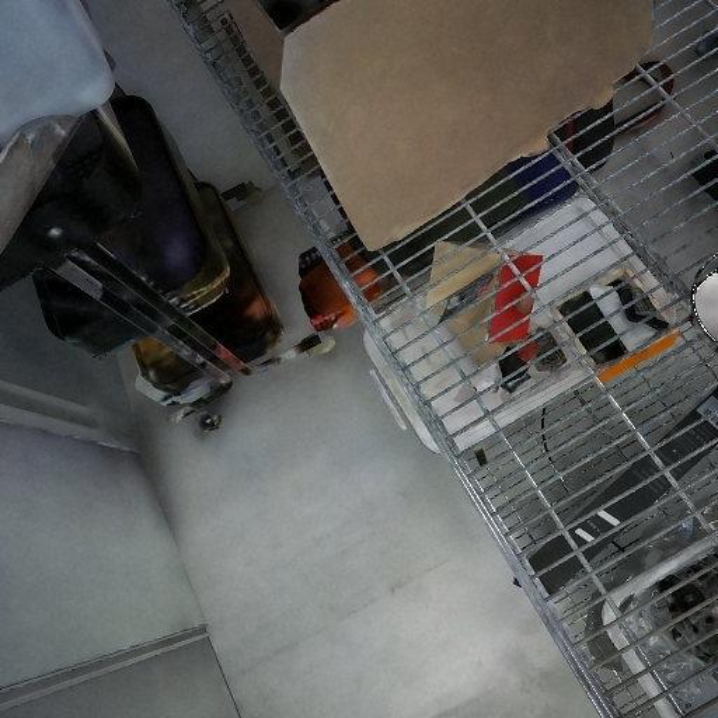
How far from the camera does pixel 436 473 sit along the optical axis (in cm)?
126.0

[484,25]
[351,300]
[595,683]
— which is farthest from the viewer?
[351,300]

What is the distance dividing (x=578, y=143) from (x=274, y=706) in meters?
1.351

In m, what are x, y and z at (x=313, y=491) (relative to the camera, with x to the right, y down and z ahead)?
(-0.099, 0.289, 1.306)

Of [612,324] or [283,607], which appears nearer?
[612,324]

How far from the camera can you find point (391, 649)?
118.5cm

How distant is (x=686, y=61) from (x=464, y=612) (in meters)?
1.335

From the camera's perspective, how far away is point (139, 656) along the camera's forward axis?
1.017 meters

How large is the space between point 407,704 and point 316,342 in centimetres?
74.1

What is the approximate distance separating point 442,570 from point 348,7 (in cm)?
103.0

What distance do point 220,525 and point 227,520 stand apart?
0.061 feet

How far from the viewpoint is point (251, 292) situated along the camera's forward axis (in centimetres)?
125.8

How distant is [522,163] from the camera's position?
1.048m

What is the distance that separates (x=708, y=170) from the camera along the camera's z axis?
1.240 meters

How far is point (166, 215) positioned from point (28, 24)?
467mm

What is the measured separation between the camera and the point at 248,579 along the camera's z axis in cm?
128.3

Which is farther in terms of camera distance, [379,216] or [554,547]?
[554,547]

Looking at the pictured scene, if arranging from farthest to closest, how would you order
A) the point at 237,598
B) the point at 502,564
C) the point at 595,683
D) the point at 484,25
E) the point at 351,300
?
the point at 237,598 > the point at 502,564 > the point at 351,300 > the point at 484,25 > the point at 595,683

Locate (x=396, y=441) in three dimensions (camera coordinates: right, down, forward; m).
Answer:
(0.081, 0.178, 1.298)

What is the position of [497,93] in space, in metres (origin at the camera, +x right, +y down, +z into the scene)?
(0.137, -0.264, 0.593)

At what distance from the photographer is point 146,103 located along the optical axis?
1080mm

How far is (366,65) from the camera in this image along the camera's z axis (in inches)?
20.01

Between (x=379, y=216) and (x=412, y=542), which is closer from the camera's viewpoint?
(x=379, y=216)
